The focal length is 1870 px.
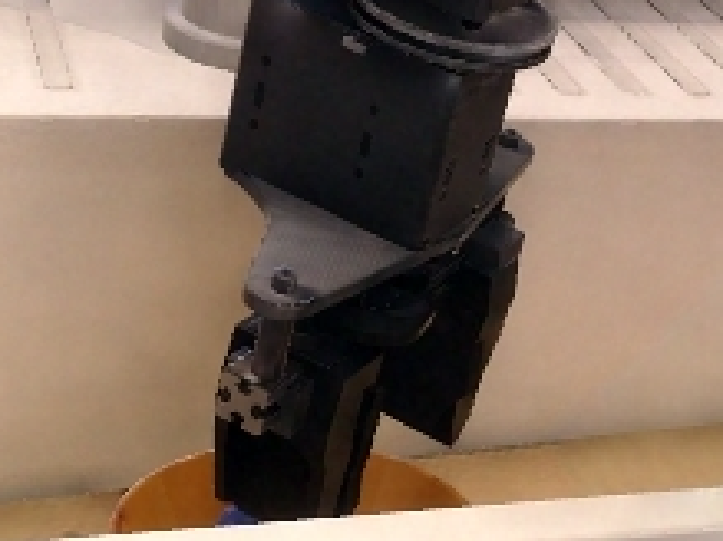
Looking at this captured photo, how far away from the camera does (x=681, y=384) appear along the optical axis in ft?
1.67

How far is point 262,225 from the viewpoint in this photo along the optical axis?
0.46 meters

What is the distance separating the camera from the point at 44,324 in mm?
454

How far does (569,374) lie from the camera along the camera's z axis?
1.631 feet

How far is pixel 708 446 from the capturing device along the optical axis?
50.5 cm

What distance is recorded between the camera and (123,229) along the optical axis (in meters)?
0.45

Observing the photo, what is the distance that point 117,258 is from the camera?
45.0cm

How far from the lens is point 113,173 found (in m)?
0.44

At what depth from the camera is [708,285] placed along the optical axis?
49.5cm
